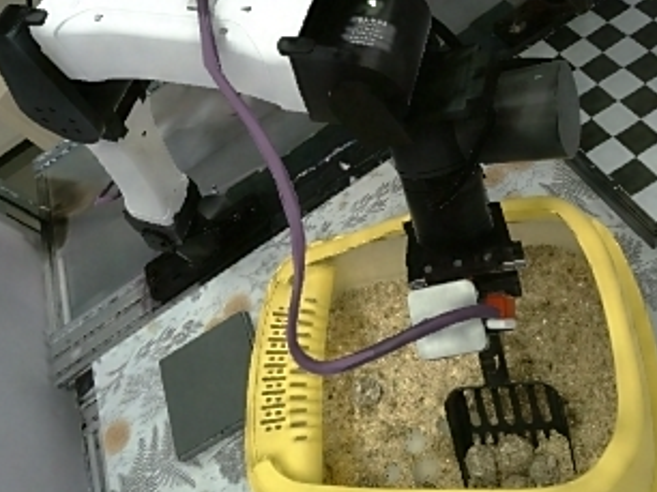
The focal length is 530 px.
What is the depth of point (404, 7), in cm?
29.9
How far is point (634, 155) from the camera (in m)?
0.573
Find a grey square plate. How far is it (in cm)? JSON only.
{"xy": [200, 364], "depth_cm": 65.0}
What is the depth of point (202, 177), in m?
0.858
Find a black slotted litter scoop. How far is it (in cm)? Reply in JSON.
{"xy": [494, 379], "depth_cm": 46.3}
